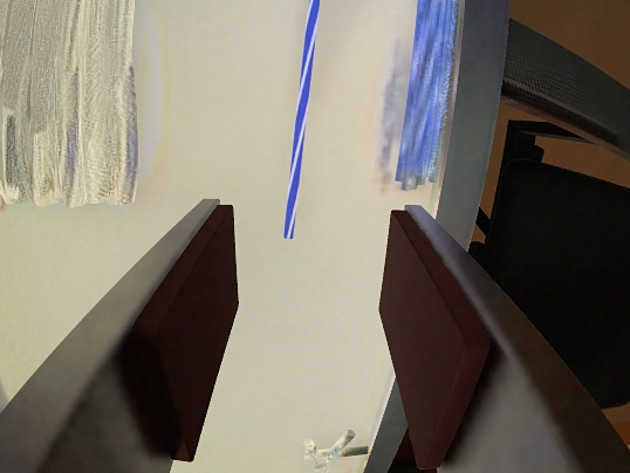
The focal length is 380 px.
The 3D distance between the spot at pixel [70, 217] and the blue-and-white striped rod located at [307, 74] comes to 9.2 centimeters.
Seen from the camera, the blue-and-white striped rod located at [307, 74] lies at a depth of 9.9 centimeters.
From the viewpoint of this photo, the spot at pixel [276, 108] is 10.6 centimeters away.
